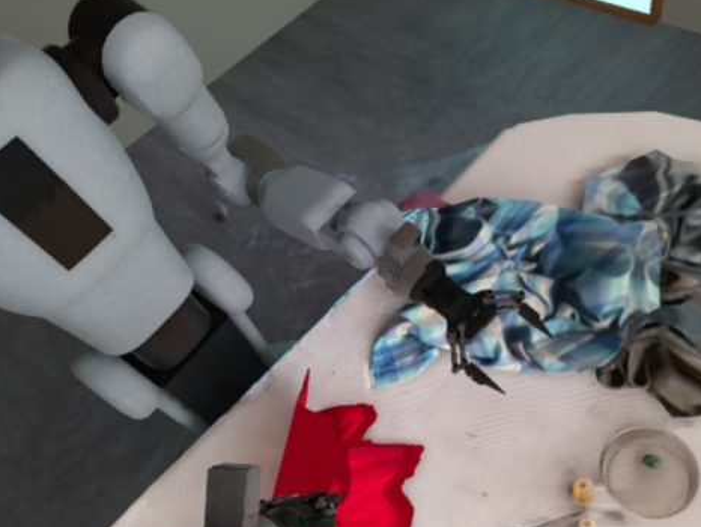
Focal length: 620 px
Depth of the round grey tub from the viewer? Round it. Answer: 81cm.
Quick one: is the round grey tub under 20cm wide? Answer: Yes.
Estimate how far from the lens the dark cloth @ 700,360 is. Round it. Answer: 86cm.
